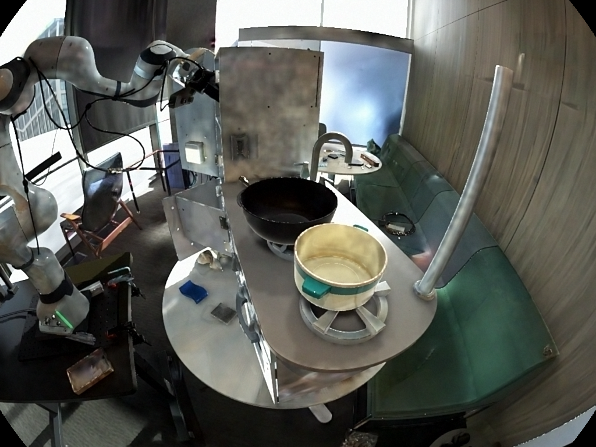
The camera sees the black wok near (269,217) at a depth of 47.0 cm.
The cream pot near (326,268) sits 36.3 cm from the camera.
The depth of the lounge chair near (100,199) is 170.9 cm.
The real-world distance between the lounge chair near (100,199) and the blue sponge near (199,291) is approximately 173.8 cm.
Of the blue sponge near (199,291) and the shallow rectangular box near (87,370), the camera is closer to the shallow rectangular box.
From where the picture was taken, point (202,160) is about 89.7 cm away.
Along the camera's viewing axis, point (262,385) is 59.8 cm out.
Between point (426,197) and point (323,226), the lens is nearest to point (323,226).
